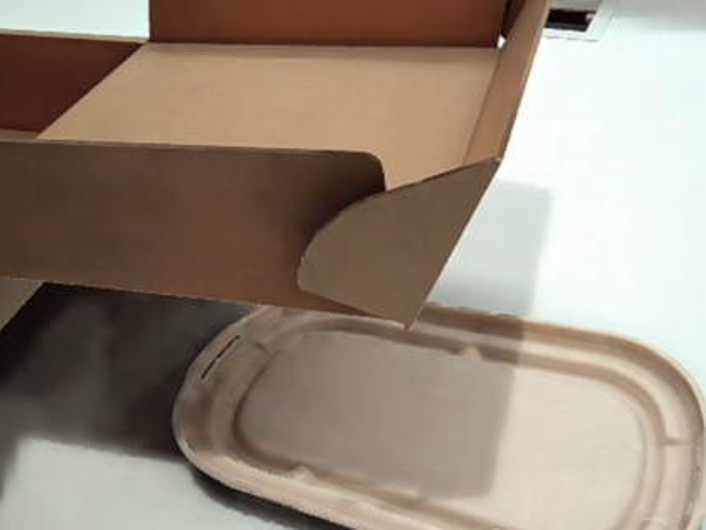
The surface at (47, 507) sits 31.2 centimetres from the camera.
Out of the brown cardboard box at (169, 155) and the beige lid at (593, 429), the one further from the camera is the beige lid.
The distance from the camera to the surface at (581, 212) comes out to 44.2 centimetres.
